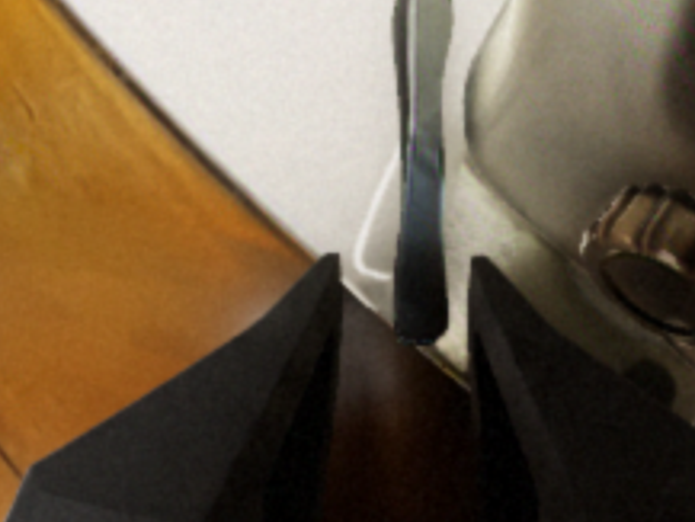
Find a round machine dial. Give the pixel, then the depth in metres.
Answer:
[670, 286], 0.085 metres

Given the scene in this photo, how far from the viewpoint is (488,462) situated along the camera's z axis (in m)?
0.097

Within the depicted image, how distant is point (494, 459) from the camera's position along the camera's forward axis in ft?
0.319

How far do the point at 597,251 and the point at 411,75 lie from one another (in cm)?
6.6

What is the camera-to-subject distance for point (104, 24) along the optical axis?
0.147 m

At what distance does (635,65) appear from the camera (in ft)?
0.243

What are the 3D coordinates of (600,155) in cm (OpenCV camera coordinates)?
(4.5, -1.8, 9.9)

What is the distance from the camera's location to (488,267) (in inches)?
4.13

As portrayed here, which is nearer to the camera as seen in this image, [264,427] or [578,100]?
[264,427]

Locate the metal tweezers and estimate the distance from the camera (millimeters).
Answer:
(414,46), 137 millimeters

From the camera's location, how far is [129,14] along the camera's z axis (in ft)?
0.482

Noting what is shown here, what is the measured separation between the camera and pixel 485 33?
0.473 feet

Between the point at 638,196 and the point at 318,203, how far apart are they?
73 millimetres

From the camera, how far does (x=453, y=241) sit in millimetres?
136

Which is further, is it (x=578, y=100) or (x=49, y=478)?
(x=578, y=100)

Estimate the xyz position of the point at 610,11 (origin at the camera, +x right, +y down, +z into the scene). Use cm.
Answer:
(3.6, -3.3, 7.1)

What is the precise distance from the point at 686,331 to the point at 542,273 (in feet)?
0.152

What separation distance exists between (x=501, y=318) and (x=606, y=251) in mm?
22
